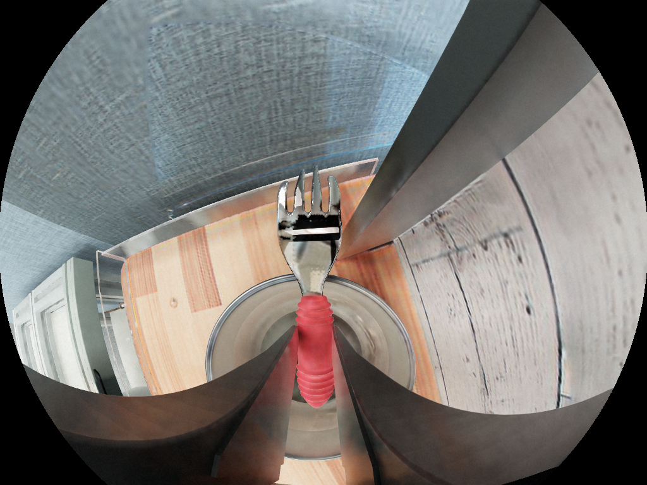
Let me know the depth of the fork near [302, 239]. Tell me briefly.
Answer: About 9.1 cm.
I need to know if the point at [311, 441] is closer than 30 cm to the camera. Reply YES or NO.
Answer: YES
Depth reading at the point at [90, 335]? Tell me briefly.
Answer: Estimated at 15.2 cm.
Along the viewing direction, how far away is the point at [97, 314]? Tell me briefly.
Answer: Estimated at 17.8 cm.
